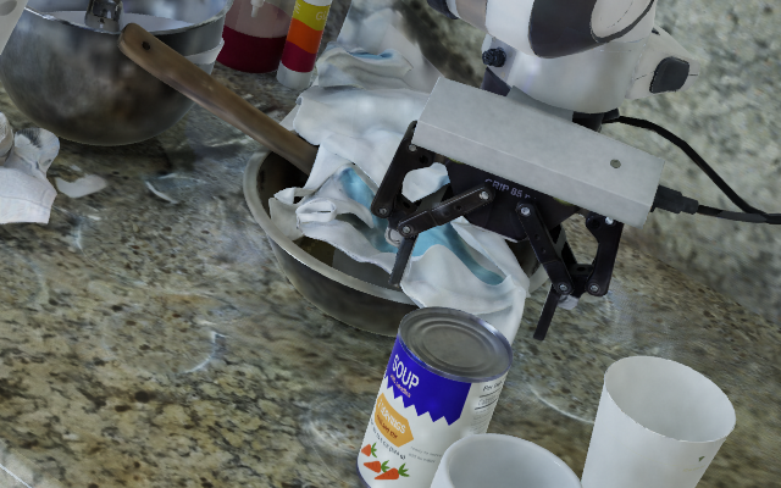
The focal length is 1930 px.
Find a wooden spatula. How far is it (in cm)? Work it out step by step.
Position in the image: (281, 143)
Opposite edges: (209, 111), (226, 87)
Size in the image = sqrt((226 - 209)^2 + (111 - 87)^2) = 29 px
Physical size ≈ 2.3 cm
Distance from the camera = focal length * physical size / size in the image = 1930 * 2.3 / 29 = 153.1 cm
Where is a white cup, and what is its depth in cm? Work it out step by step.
Position in the image: (673, 421)
Opposite edges: (596, 417), (722, 444)
Size in the image = sqrt((722 - 596)^2 + (444 - 417)^2) = 129 px
Physical size ≈ 8.0 cm
Distance from the camera = focal length * physical size / size in the image = 1930 * 8.0 / 129 = 119.7 cm
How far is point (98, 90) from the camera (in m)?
1.44
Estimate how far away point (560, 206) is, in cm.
114.1
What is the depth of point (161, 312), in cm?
135.6
